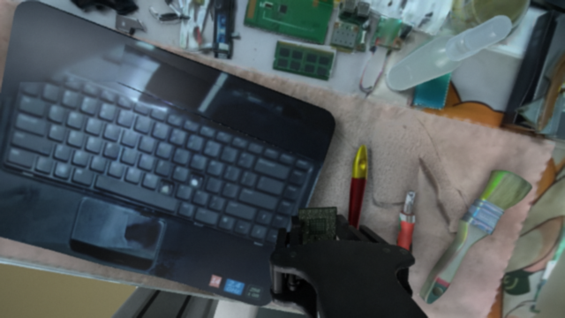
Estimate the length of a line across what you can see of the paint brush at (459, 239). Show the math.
Real size ≈ 18.2 cm
Opposite edges: (422, 284), (516, 174)
Apparent size = sqrt((516 - 422)^2 + (284 - 174)^2) = 145 px
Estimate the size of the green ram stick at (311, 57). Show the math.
Real size ≈ 6.9 cm
Opposite edges: (275, 51), (333, 62)
Apparent size = sqrt((333 - 275)^2 + (62 - 51)^2) = 59 px
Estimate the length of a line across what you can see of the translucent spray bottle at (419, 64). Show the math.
Real size ≈ 8.1 cm
Opposite edges: (388, 77), (466, 45)
Apparent size = sqrt((466 - 388)^2 + (77 - 45)^2) = 84 px
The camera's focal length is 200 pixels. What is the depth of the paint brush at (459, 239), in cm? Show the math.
Distance = focal length * real size / apparent size = 200 * 18.2 / 145 = 25.1 cm
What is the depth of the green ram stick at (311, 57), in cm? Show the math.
Distance = focal length * real size / apparent size = 200 * 6.9 / 59 = 23.4 cm
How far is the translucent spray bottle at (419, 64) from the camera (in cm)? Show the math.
Distance = focal length * real size / apparent size = 200 * 8.1 / 84 = 19.3 cm
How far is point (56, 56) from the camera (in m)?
0.198
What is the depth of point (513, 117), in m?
0.238
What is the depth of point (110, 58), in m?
0.201
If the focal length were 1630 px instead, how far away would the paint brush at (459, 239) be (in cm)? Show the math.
Distance = focal length * real size / apparent size = 1630 * 18.2 / 145 = 204.6 cm
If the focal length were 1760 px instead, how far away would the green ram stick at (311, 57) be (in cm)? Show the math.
Distance = focal length * real size / apparent size = 1760 * 6.9 / 59 = 205.8 cm
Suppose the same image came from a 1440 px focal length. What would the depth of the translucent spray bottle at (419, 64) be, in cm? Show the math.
Distance = focal length * real size / apparent size = 1440 * 8.1 / 84 = 138.9 cm
